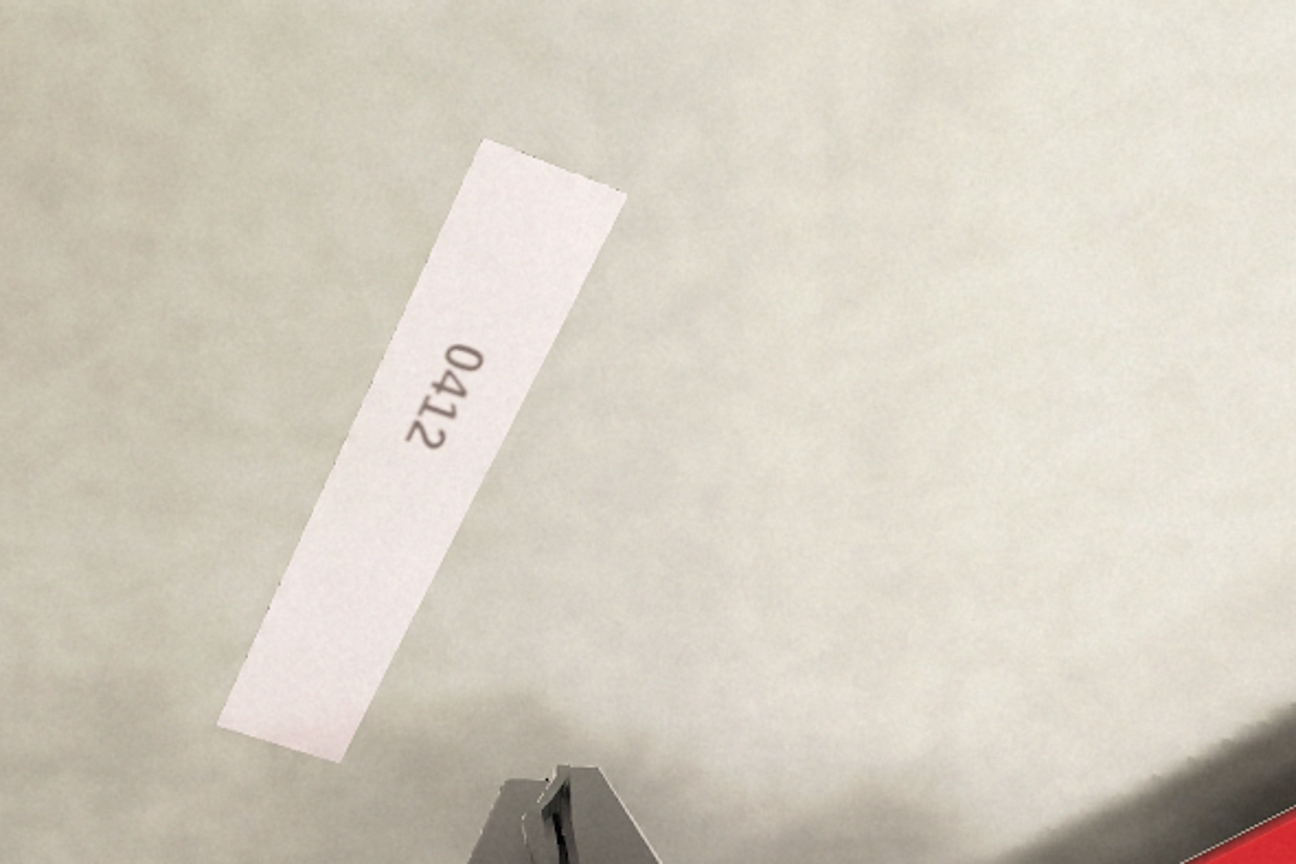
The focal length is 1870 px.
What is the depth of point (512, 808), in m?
0.13
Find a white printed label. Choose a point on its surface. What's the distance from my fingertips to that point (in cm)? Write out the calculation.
Where the fingertips would meet: pixel (564, 862), depth ~ 14.4 cm
White printed label: pixel (393, 529), depth ~ 15.8 cm
Ahead = object depth - fingertip depth = 15.8 - 14.4 = 1.4 cm
Right of the fingertips ~ -1.4 cm
Down from the fingertips ~ -2.5 cm
Total distance = sqrt(ahead**2 + right**2 + down**2) = sqrt(1.4**2 + (-1.4)**2 + (-2.5)**2) = 3.2 cm
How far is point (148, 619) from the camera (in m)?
0.16
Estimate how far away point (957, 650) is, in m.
0.17
